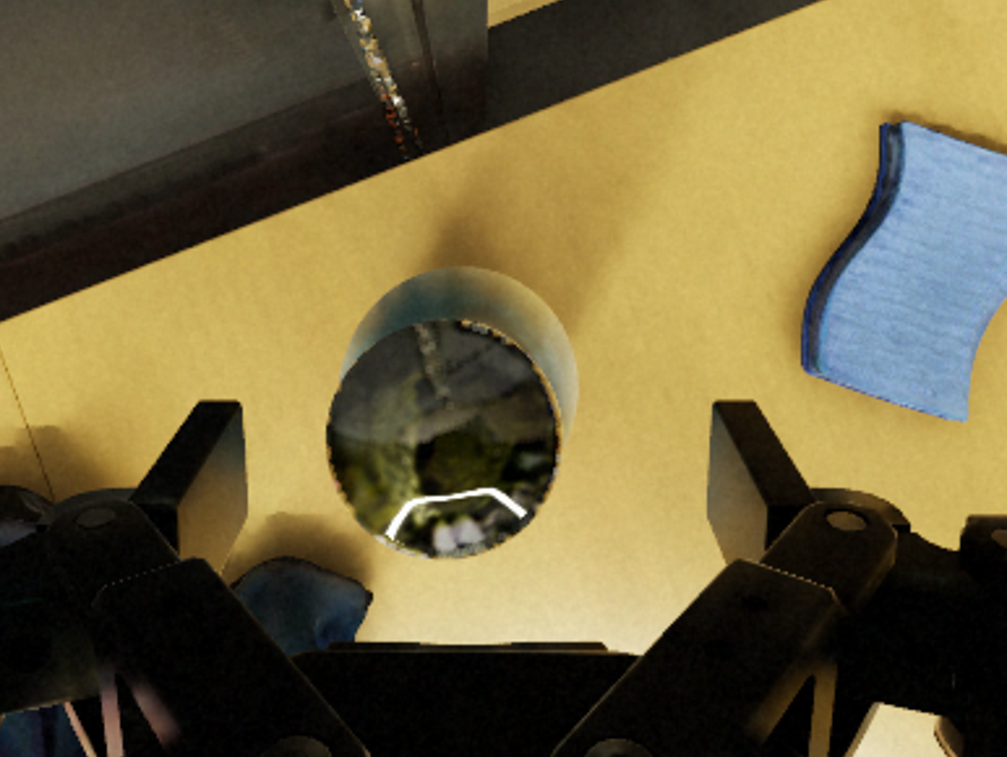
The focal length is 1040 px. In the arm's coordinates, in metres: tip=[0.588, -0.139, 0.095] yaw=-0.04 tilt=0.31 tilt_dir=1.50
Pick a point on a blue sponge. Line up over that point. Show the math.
Blue sponge: at (948, 278)
Going straight down, the gripper lands at: (475, 425)
Error right in the image ~ 0.186 m
Error up in the image ~ 0.034 m
Image right, in the arm's axes = (cos(yaw), sin(yaw)) = (cos(-0.04), sin(-0.04)) = (0.999, -0.040)
Image up, in the arm's axes = (-sin(yaw), cos(yaw)) = (0.040, 0.999)
Move = error right * image right + error up * image up = 0.186 * (0.999, -0.040) + 0.034 * (0.040, 0.999) = (0.187, 0.027) m
Target = tip + move = (0.588, -0.139) + (0.187, 0.027) = (0.775, -0.112) m
Distance to move = sqrt(0.187**2 + 0.027**2) = 0.189 m
Lined up before moving (within 0.02 m)? 0.189 >= 0.02, so no
